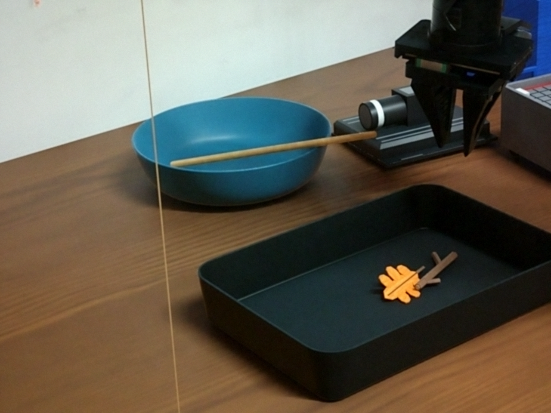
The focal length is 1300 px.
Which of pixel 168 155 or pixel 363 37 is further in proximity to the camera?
pixel 363 37

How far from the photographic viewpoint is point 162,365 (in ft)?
3.31

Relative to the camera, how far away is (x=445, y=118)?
3.705ft

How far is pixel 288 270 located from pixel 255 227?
0.12 m

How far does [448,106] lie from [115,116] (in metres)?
0.48

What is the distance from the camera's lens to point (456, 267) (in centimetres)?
112.4

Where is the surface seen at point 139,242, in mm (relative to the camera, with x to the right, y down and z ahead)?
(-126, 33, 1209)

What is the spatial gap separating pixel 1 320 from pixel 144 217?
216mm

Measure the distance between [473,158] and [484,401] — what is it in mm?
452

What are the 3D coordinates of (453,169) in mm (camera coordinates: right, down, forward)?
(181, -38, 1325)

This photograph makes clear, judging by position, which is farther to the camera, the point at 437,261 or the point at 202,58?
the point at 202,58

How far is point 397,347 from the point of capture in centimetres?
96.2

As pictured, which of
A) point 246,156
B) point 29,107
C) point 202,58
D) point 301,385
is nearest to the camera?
point 301,385

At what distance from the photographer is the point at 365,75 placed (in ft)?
5.24

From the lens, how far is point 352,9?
163.5 centimetres

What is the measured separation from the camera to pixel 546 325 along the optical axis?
3.394ft

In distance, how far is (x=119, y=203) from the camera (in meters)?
1.29
